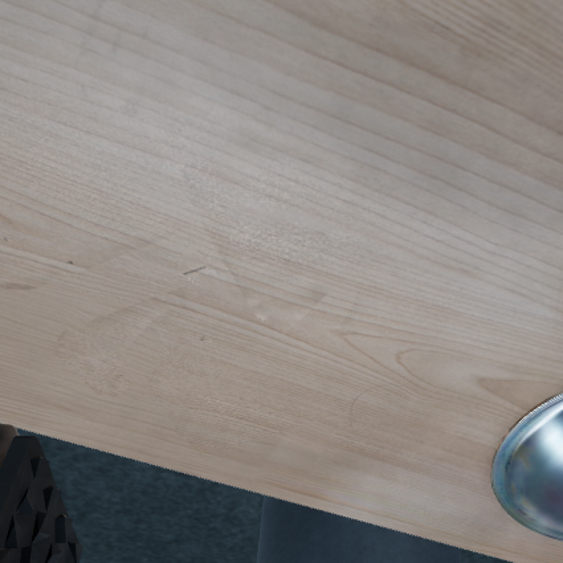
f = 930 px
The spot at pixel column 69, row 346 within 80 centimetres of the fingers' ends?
Yes
